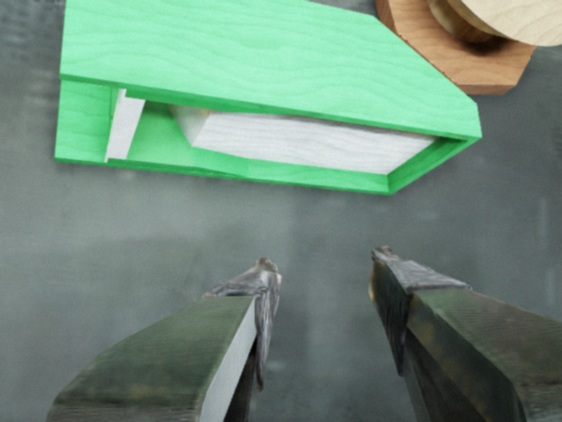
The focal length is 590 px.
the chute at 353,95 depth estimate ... 18.3cm.
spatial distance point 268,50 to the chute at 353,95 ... 3.0cm.
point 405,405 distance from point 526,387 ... 15.7cm.
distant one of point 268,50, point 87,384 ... Point 268,50.
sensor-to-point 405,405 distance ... 22.2cm.
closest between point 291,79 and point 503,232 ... Point 291,79.
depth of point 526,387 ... 7.4cm.
